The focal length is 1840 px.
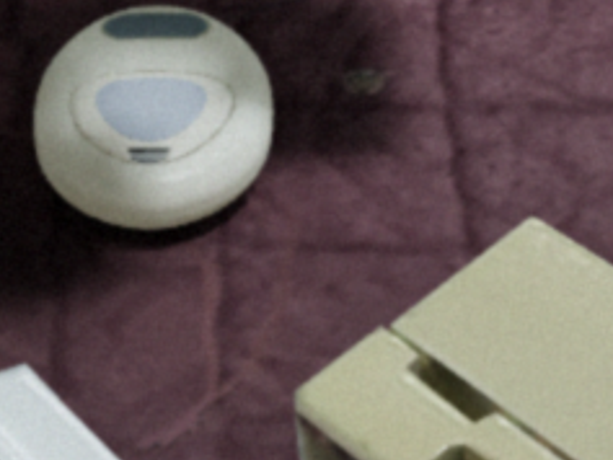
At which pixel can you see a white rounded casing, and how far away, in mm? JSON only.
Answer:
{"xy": [125, 109], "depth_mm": 409}

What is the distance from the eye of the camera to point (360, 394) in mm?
322

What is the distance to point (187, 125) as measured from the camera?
0.405 meters

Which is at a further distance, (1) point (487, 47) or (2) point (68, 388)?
(1) point (487, 47)

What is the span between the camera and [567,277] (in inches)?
13.33

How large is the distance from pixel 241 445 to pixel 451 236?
0.076m

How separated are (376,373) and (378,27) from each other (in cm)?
16.2

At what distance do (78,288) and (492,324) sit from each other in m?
0.102

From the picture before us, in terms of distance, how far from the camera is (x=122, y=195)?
1.292 ft

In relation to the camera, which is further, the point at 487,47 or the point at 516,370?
the point at 487,47

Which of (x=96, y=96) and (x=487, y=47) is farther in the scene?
(x=487, y=47)

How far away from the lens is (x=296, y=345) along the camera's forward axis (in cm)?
38.0

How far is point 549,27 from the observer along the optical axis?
0.465 m

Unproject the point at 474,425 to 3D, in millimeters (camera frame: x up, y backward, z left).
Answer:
(-33, -315, -28)

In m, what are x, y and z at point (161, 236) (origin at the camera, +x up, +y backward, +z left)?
(-0.001, -0.406, 0.032)

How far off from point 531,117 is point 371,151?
0.039 m

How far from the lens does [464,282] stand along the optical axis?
339 millimetres

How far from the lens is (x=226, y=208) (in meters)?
0.414
